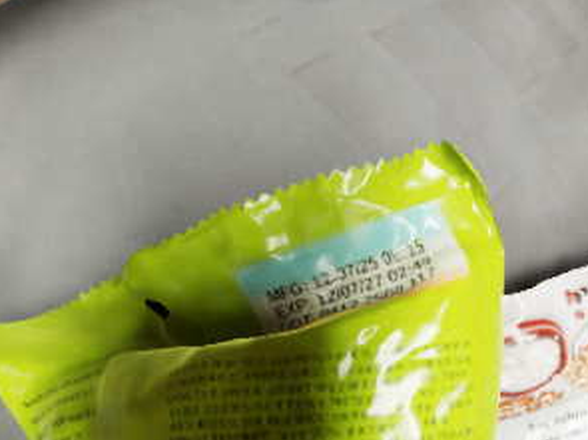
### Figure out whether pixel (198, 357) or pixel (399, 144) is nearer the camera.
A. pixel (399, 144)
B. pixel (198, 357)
B

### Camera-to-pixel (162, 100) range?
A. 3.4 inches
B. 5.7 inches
B

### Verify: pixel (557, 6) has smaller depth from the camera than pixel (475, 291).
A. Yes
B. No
B

